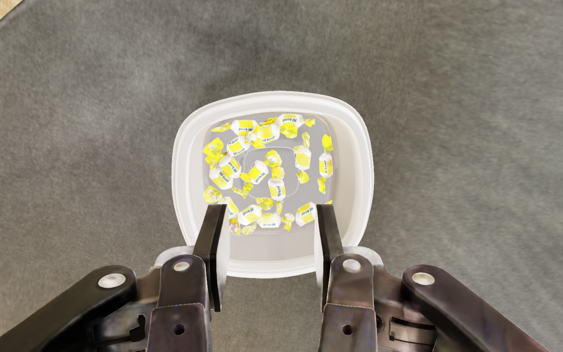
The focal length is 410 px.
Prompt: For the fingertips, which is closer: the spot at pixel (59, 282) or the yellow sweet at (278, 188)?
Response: the yellow sweet at (278, 188)

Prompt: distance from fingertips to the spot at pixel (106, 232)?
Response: about 0.319 metres

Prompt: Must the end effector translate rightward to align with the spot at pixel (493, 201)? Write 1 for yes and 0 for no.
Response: 1

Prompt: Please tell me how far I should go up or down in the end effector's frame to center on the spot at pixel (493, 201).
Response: down by 0.122 metres

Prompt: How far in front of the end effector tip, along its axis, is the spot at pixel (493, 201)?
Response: about 0.265 metres

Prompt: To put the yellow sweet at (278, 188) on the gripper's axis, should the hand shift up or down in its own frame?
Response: down

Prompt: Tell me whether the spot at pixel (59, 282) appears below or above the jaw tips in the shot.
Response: below

